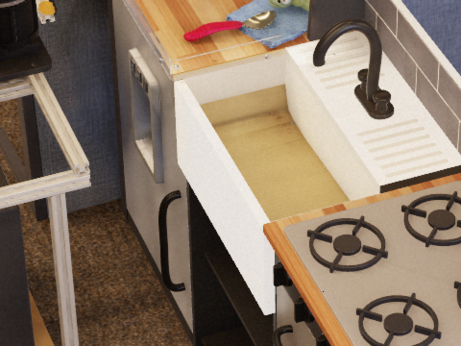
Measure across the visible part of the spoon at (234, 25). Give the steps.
Physical size ≈ 13.0 cm
Opposite edges: (183, 36), (275, 17)
Size in the image = √((275 − 183)² + (36 − 17)²) = 94 px
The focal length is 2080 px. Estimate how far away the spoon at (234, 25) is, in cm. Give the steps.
Distance from the camera = focal length × physical size ÷ size in the image = 2080 × 13.0 ÷ 94 = 287.7 cm
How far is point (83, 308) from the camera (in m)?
3.23
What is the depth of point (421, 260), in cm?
248.7
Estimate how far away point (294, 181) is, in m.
2.77
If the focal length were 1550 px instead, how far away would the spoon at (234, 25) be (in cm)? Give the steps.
Distance from the camera = focal length × physical size ÷ size in the image = 1550 × 13.0 ÷ 94 = 214.4 cm
